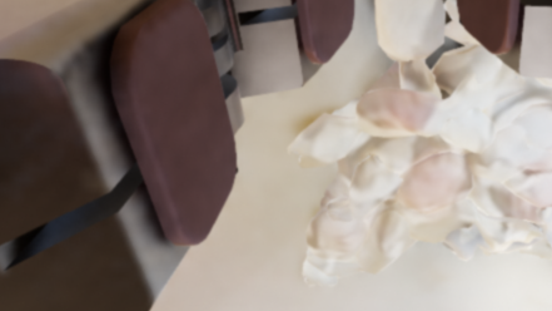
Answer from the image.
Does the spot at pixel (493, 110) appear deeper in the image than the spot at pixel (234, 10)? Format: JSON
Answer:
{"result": true}
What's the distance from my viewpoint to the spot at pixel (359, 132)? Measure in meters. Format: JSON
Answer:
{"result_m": 0.185}
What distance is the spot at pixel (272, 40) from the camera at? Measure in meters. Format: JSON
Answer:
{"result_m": 0.110}
